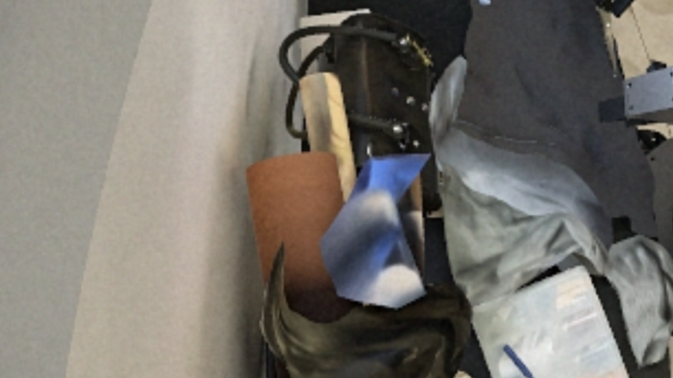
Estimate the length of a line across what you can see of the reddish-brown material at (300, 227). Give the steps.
Physical size ≈ 18.4 cm
Edges: (288, 154), (317, 322)
Size in pixels = √((317 − 288)² + (322 − 154)²) = 170 px
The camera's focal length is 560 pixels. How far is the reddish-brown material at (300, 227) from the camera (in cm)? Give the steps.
Depth = focal length × physical size / size in pixels = 560 × 18.4 / 170 = 60.6 cm
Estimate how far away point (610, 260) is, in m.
0.707
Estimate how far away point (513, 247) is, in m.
0.721
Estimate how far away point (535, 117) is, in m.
0.778
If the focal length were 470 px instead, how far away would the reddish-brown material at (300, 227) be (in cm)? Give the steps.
Depth = focal length × physical size / size in pixels = 470 × 18.4 / 170 = 50.9 cm
